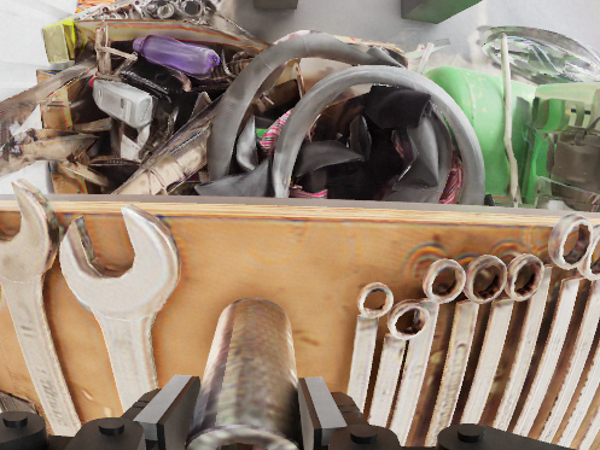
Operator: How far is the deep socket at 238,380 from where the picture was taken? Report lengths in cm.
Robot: about 8.5 cm
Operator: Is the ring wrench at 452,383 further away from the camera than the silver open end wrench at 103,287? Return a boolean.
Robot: true
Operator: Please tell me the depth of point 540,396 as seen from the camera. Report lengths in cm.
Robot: about 14.9 cm
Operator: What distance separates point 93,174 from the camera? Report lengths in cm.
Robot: about 93.2 cm
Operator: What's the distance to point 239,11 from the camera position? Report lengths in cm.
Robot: about 102.6 cm
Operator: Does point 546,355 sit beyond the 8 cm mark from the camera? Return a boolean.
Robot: true
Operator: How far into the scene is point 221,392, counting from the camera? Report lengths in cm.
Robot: about 8.1 cm
